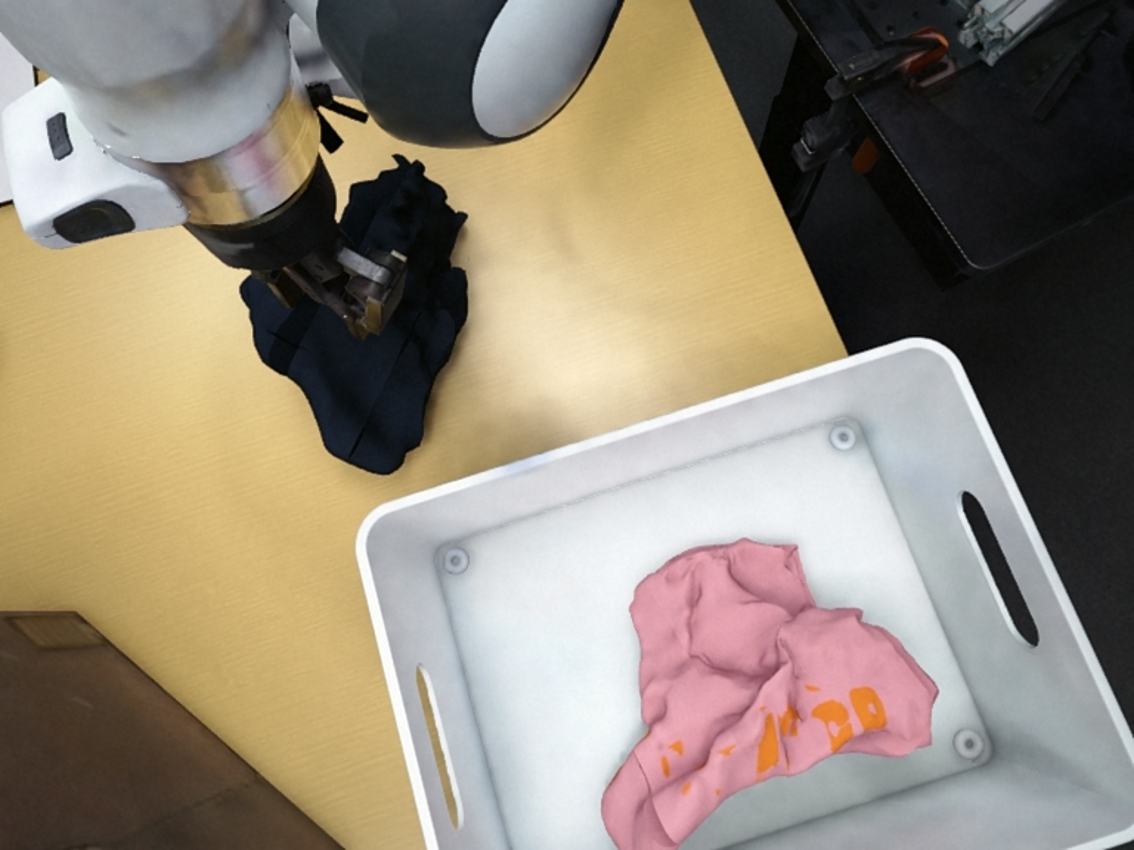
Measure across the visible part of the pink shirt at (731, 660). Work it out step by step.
Real span ≈ 16.3 cm
Edge pixels: (686, 550), (778, 776)
Span in the image = √((778 - 686)² + (776 - 550)²) = 244 px
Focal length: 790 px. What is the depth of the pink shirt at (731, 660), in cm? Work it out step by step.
Depth = focal length · real span / span in the image = 790 · 16.3 / 244 = 52.8 cm
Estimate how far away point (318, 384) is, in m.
0.55
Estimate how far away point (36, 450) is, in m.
0.67
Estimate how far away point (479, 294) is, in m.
0.68
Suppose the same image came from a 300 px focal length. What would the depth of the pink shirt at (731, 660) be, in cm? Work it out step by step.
Depth = focal length · real span / span in the image = 300 · 16.3 / 244 = 20.0 cm
